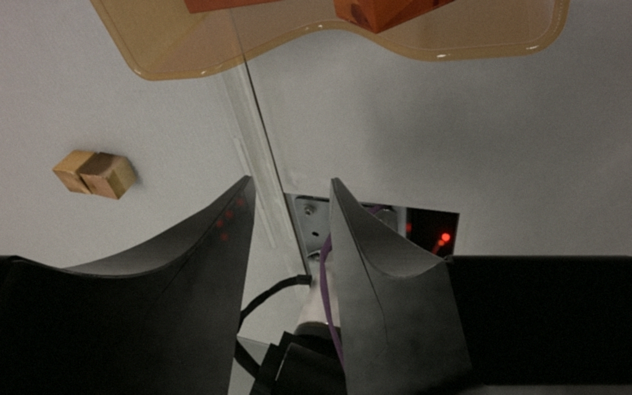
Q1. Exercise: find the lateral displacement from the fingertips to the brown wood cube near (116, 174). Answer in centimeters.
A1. 16.7 centimeters left

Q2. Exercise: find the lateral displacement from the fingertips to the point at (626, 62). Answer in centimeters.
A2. 14.3 centimeters right

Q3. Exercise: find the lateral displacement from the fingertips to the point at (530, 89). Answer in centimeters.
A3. 11.3 centimeters right

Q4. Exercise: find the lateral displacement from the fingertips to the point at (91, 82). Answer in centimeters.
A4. 16.2 centimeters left

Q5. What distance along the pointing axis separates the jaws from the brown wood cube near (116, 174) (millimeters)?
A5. 117 millimeters

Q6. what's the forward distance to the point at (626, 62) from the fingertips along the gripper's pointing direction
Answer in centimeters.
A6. 5.4 centimeters

